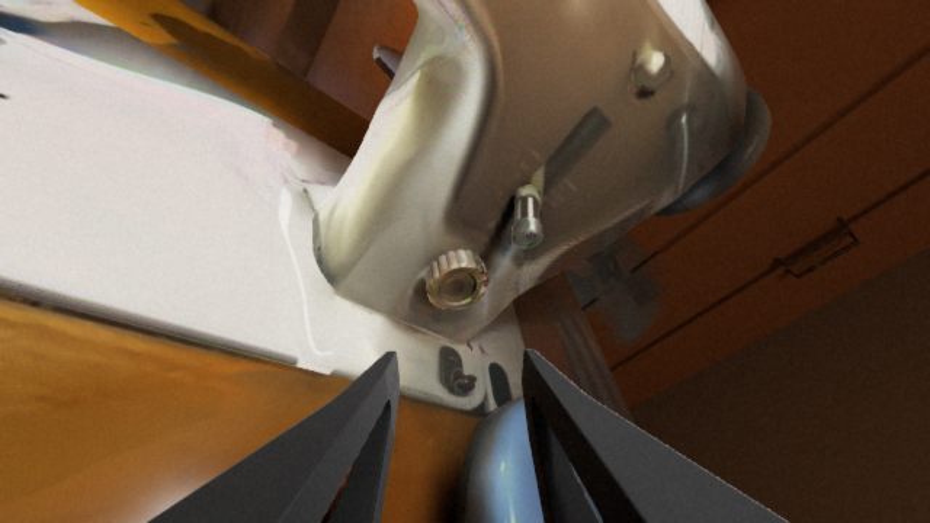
In this photo, of the round machine dial and the silver sewing machine lever, the one closer to the camera is the silver sewing machine lever.
The real-world width of the round machine dial is close to 1.1 inches.
